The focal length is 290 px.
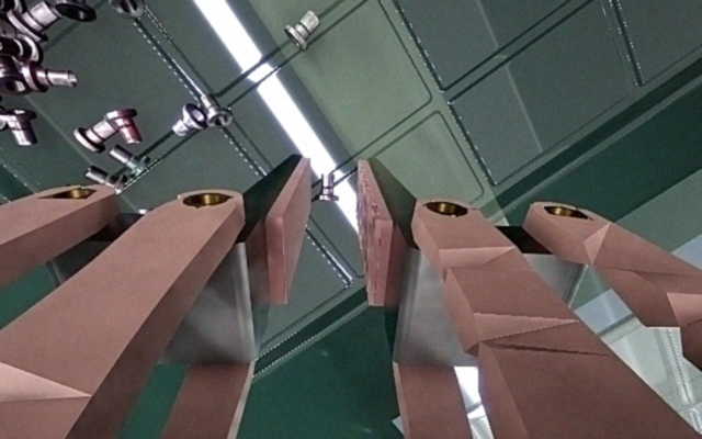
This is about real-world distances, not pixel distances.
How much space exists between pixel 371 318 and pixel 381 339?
13mm

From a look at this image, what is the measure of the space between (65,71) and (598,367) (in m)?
0.143

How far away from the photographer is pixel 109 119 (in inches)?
3.78

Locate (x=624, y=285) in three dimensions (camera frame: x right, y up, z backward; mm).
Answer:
(28, -7, -30)

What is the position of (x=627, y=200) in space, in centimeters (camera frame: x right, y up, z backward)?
(13.1, 0.9, -13.9)

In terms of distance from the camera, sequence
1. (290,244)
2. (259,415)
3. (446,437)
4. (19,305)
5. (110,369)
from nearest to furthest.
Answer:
(110,369) < (446,437) < (290,244) < (19,305) < (259,415)

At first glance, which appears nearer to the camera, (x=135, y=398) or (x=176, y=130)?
(x=135, y=398)

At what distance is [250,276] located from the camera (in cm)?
4.4

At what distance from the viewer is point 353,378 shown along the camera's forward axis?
15.1 cm

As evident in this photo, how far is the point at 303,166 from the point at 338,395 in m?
0.125

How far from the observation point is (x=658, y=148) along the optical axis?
0.437ft

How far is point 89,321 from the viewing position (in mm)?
20

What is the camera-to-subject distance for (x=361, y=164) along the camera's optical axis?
0.099 m

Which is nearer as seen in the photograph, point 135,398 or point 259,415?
point 135,398

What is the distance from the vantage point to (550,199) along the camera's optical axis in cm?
13.4

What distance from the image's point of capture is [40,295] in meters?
0.122

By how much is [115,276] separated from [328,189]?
90mm
